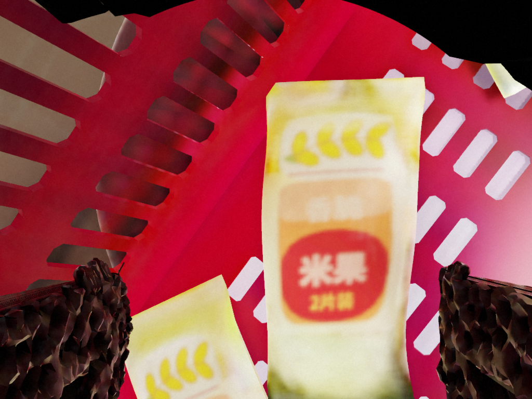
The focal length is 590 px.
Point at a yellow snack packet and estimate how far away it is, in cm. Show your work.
Position in the image: (334, 236)
Endpoints: (261, 234), (415, 240)
Span in the image = √((415 - 261)² + (240 - 234)²) = 154 px
True span ≈ 4.4 cm
Depth = focal length · true span / span in the image = 590 · 4.4 / 154 = 16.9 cm
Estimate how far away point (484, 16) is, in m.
0.016
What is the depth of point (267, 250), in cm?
17.3
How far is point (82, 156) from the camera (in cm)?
14.1
